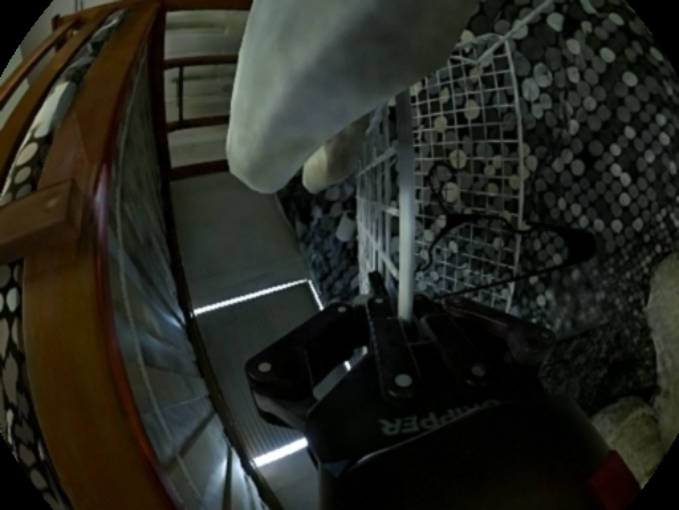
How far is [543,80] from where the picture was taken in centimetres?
29.6

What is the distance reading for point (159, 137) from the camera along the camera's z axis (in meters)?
1.01

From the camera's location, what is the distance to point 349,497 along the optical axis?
34 mm

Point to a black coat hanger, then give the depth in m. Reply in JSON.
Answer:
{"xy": [582, 241], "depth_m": 0.233}

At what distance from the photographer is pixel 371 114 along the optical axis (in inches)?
6.66

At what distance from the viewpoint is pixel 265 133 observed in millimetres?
73

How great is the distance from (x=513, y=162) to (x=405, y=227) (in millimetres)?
478

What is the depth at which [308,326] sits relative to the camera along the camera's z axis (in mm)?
106

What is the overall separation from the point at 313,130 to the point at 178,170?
1.58m

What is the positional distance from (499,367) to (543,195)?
1.552 ft

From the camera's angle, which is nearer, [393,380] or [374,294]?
[393,380]

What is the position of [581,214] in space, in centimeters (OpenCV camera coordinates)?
(42.1, -7.0, 31.9)

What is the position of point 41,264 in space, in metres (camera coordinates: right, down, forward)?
(-0.256, 0.009, 0.121)

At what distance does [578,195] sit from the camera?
31.6 cm

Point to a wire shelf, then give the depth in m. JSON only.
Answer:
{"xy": [407, 198], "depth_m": 0.100}

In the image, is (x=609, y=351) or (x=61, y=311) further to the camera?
(x=609, y=351)

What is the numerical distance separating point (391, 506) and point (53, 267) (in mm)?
269

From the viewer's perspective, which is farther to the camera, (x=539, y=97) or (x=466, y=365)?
(x=539, y=97)

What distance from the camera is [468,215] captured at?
0.39 meters
